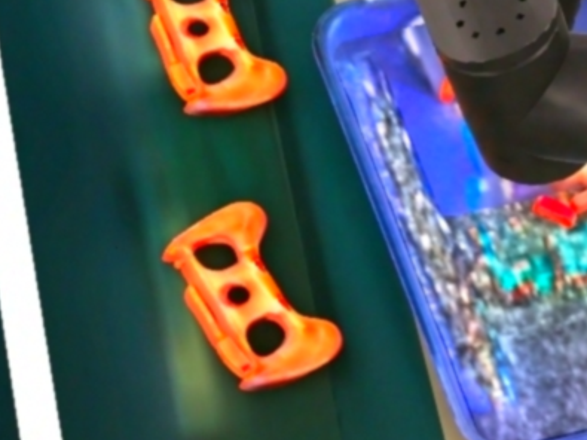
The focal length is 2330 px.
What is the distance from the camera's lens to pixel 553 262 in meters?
1.73

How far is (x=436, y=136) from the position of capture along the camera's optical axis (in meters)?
1.79

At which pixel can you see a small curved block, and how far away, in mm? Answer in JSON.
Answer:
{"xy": [568, 217], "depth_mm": 1738}

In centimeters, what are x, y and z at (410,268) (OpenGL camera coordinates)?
(8.6, -3.5, -170.7)

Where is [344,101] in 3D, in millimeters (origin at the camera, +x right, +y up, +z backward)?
(38, 89, -1766)

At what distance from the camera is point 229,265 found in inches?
67.29

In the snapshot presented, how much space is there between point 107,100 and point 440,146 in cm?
25.6

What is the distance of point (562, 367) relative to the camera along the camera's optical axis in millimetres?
1684

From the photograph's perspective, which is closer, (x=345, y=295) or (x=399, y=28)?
(x=345, y=295)

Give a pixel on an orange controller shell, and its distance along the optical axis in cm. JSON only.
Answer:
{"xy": [247, 85], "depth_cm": 176.9}

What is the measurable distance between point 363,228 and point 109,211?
19.0cm

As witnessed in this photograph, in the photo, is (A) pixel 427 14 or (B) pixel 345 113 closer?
(A) pixel 427 14

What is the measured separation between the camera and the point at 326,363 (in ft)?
5.51

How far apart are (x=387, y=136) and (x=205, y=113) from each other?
0.14m

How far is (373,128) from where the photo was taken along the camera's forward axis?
1.78m

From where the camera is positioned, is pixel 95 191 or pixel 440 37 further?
pixel 95 191

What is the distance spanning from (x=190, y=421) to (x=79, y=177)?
0.22 metres

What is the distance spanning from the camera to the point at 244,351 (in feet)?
5.42

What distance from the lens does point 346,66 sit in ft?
5.94
